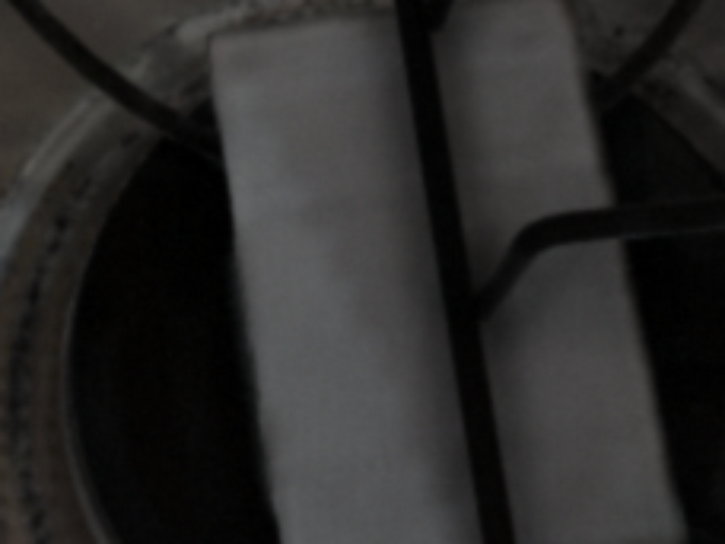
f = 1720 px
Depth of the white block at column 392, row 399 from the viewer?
0.271 m

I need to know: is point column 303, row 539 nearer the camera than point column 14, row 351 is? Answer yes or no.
yes

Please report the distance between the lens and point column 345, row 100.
0.286 m

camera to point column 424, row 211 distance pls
0.281 m

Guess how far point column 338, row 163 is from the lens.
0.282 m

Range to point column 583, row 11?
0.347 m

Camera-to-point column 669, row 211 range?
0.240 m

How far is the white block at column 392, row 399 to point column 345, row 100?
0.051 m

